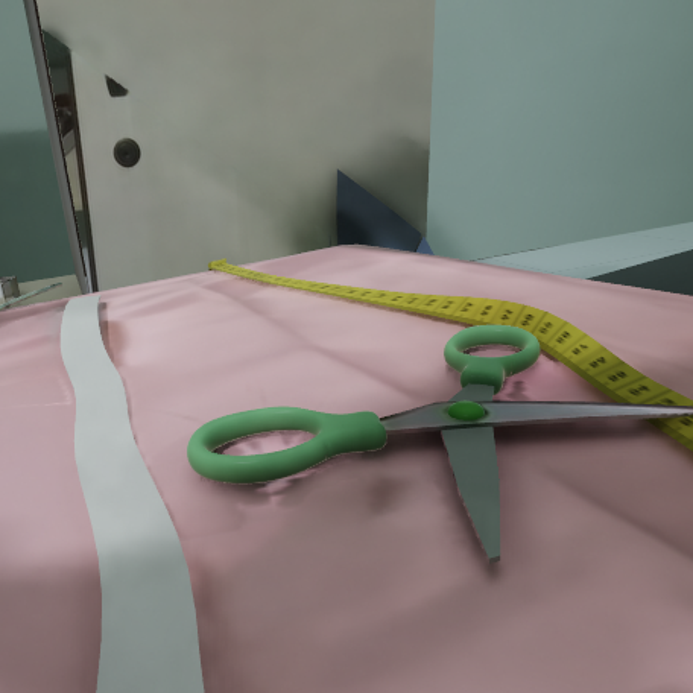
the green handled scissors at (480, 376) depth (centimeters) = 18
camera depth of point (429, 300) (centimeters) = 26
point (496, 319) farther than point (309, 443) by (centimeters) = 9
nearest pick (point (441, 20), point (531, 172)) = point (441, 20)
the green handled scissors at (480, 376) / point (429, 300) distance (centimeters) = 9
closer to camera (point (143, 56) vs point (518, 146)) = point (143, 56)
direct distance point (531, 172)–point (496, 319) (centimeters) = 182
